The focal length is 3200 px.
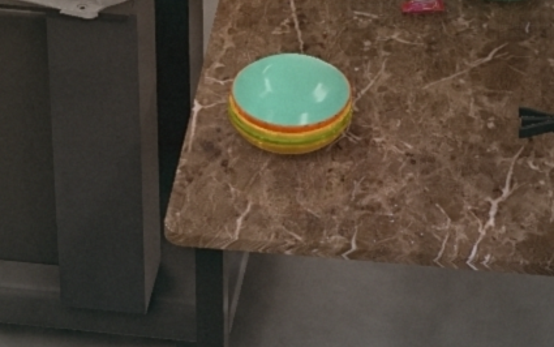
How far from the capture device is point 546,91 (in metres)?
4.664

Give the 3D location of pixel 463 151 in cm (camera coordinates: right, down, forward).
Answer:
(26.6, -3.1, 455.2)

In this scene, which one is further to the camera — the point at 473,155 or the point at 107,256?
the point at 107,256

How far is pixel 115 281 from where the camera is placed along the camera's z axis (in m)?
5.151

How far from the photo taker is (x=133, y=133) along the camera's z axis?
4957mm

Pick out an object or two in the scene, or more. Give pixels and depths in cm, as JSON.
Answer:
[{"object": "orange band", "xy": [252, 119], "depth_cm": 448.3}, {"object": "yellow band", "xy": [335, 123], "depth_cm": 449.6}]

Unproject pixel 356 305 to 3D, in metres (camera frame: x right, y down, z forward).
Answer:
(0.135, 0.224, 5.420)

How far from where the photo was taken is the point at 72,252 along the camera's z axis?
16.818 ft

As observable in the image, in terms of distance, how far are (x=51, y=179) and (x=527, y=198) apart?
39.21 inches

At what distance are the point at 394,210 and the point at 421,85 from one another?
29.4 cm

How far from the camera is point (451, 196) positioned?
14.675ft

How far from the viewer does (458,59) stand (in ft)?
15.504

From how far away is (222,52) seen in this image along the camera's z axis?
4736 millimetres

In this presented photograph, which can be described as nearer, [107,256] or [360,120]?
[360,120]

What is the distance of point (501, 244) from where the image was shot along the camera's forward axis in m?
4.390

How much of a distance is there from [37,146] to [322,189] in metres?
0.785

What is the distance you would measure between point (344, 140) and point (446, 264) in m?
0.291
